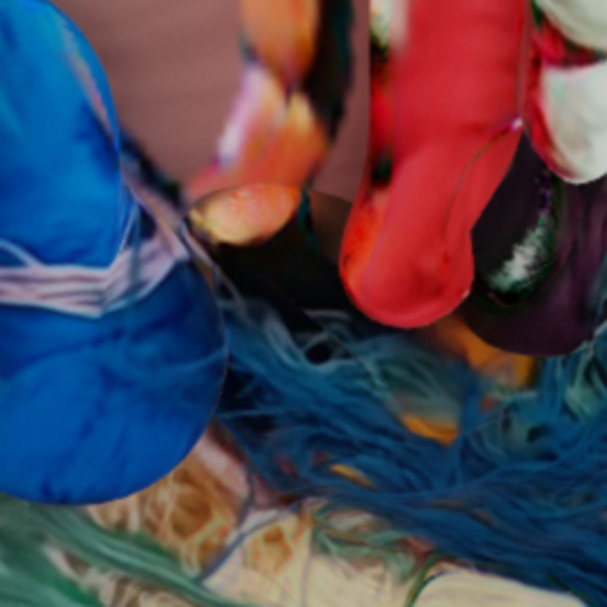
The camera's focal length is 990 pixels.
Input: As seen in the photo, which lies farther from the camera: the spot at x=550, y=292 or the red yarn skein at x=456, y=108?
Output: Looks like the spot at x=550, y=292.
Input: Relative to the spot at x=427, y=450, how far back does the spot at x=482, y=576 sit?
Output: Just about 9.9 centimetres.
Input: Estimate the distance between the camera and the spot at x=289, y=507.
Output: It's 41.9 centimetres away.
